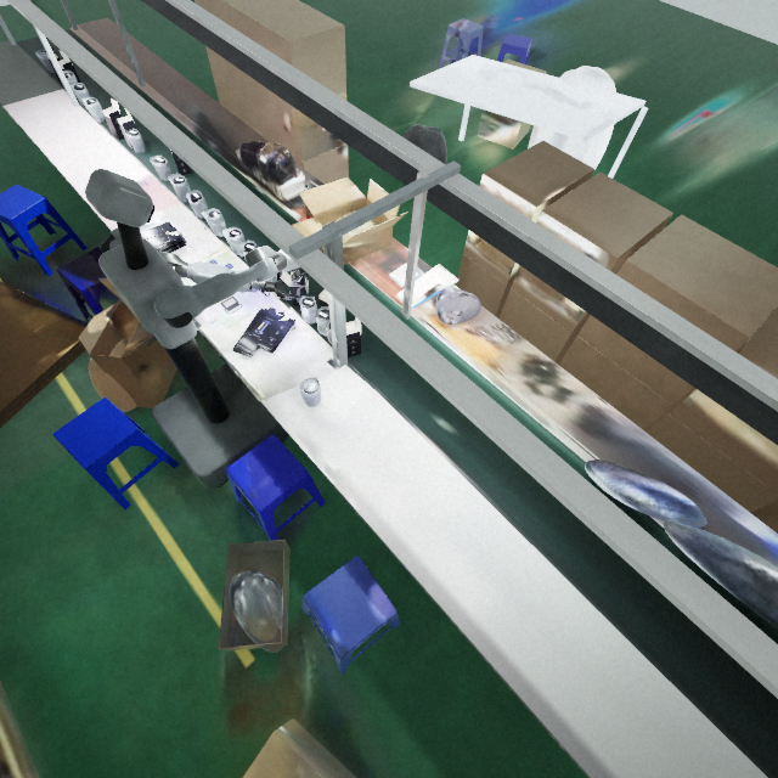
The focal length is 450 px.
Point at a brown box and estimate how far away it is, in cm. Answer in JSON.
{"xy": [246, 615], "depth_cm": 206.8}
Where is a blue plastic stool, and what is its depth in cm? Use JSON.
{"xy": [257, 468], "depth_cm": 220.2}
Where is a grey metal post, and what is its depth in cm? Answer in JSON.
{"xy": [338, 326], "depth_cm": 188.8}
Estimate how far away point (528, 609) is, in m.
1.624
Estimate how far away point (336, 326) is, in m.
1.884
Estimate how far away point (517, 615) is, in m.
1.611
